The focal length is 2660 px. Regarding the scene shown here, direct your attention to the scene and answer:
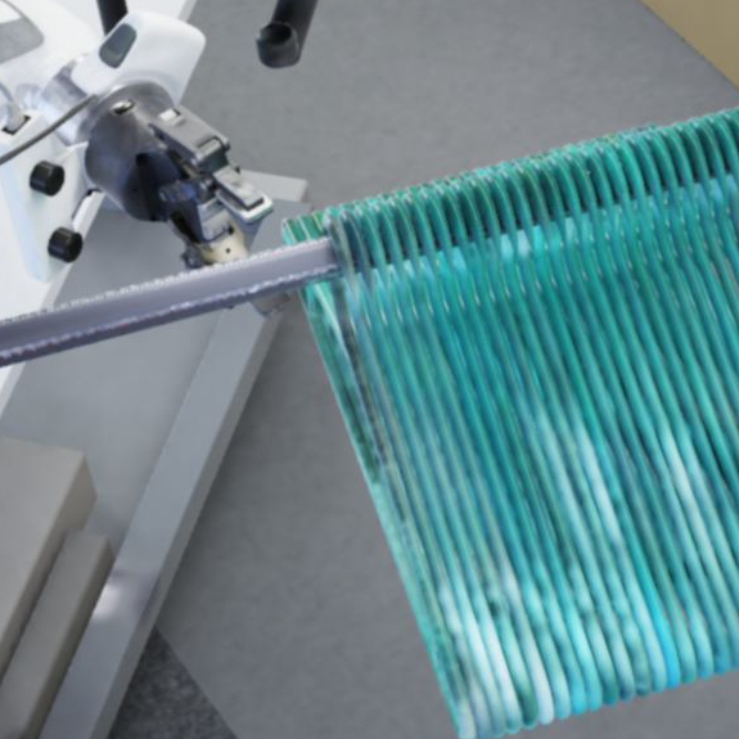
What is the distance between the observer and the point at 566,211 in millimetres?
1482

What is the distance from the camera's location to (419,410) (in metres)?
1.536

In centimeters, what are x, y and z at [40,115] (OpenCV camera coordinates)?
(-21.6, -16.7, 174.6)

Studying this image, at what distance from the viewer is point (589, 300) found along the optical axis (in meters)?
1.559

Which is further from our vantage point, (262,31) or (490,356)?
(262,31)

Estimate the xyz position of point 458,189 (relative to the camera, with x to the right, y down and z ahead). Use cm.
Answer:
(4.9, -10.0, 147.5)

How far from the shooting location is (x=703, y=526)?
4.979 feet

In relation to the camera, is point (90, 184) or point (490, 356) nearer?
point (490, 356)

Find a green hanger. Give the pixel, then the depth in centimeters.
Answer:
(450, 670), 148.7 centimeters

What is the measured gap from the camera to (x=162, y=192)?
5.797 ft

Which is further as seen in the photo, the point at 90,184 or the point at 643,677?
the point at 90,184

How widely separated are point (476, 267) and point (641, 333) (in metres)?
0.104

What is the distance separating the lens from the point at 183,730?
3167 millimetres

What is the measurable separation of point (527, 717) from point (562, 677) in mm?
30

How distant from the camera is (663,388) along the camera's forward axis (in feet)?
5.061

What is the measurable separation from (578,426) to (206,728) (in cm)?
170.9

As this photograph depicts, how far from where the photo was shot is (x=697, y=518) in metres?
1.518

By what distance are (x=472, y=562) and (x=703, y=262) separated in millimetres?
228

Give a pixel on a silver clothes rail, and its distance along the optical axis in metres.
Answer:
(267, 275), 1.462 metres
